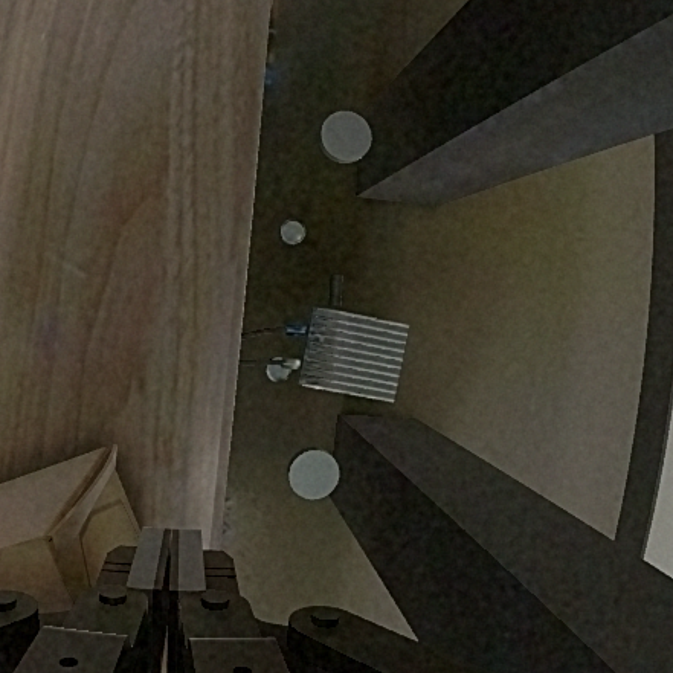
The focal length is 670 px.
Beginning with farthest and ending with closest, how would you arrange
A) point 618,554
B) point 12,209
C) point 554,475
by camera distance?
point 554,475 > point 618,554 > point 12,209

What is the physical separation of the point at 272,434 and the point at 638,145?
892 mm

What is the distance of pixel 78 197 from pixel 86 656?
16.3cm

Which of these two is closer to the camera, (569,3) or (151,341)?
(151,341)

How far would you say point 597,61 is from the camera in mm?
409

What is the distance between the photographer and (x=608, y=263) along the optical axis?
1204 millimetres

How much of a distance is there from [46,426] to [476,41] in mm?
558

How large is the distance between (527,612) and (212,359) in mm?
338

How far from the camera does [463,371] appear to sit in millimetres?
1157

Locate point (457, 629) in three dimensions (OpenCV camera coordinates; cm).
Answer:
(11.2, 25.1, 54.3)

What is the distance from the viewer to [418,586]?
0.650m

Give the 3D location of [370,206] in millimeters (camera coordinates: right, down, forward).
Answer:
(59, -214, 1105)

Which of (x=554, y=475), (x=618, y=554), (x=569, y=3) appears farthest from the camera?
(x=554, y=475)

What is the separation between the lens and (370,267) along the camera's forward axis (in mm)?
1111

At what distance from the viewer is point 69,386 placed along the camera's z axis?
0.206 meters

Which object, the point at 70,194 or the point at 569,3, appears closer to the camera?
the point at 70,194

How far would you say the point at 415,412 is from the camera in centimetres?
114.4

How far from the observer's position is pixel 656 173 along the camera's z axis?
3.964 ft

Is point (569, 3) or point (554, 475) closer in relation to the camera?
point (569, 3)

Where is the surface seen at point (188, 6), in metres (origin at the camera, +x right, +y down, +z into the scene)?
(-0.046, -0.112, 0.205)

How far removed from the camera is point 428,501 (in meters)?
0.660

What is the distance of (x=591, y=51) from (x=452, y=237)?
732mm

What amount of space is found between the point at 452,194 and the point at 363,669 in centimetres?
95.3
